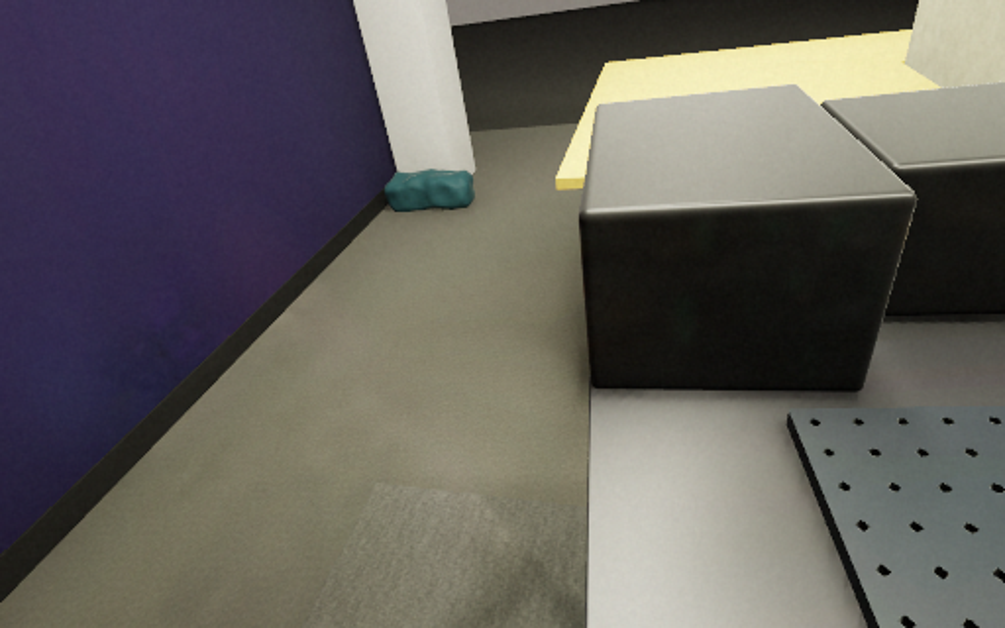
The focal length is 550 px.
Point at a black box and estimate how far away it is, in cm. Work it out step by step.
Pixel: (754, 267)
Endpoints: (579, 235), (904, 239)
Size in the image = √((904 - 579)² + (239 - 235)²) = 325 px
Real size ≈ 18.8 cm
Distance = focal length × real size / size in the image = 550 × 18.8 / 325 = 31.8 cm
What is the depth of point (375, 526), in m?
1.448
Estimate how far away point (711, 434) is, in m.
0.379
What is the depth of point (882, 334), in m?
0.438
